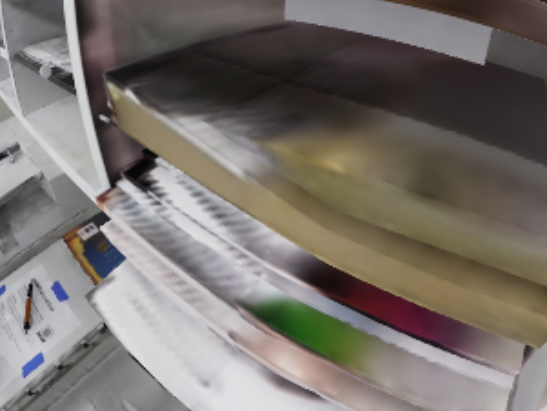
* **Euclidean the spot at x=99, y=90–the white paper sheet at x=4, y=339:** 65.7 centimeters
* **d(the envelope at x=418, y=271, the spot at x=4, y=142):** 111.3 centimeters
* **the envelope at x=418, y=271 camera range:** 9.0 centimeters
* **camera proximity the spot at x=160, y=213 vs the white paper sheet at x=4, y=339:** the spot at x=160, y=213
* **the spot at x=4, y=142 z distance from camera:** 77.7 centimeters
